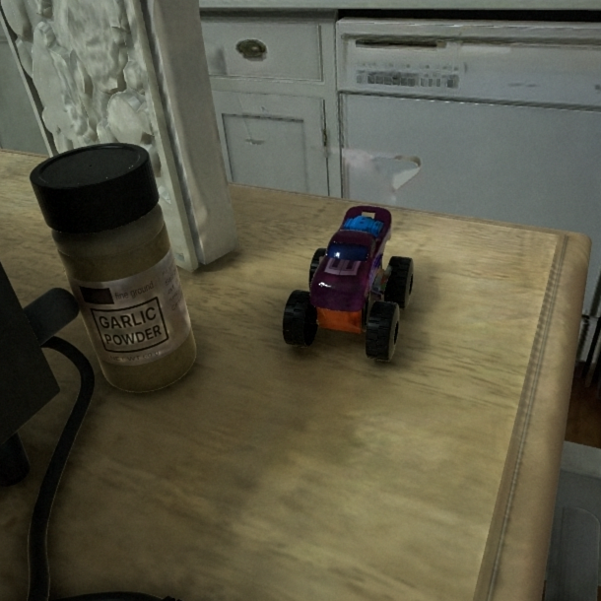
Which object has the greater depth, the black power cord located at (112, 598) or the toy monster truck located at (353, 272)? toy monster truck
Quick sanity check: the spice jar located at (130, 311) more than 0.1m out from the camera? Yes.
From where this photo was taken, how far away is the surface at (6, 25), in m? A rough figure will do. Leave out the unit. 0.34
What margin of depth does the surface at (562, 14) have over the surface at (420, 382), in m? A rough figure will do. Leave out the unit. 0.78
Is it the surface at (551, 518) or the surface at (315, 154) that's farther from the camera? surface at (315, 154)
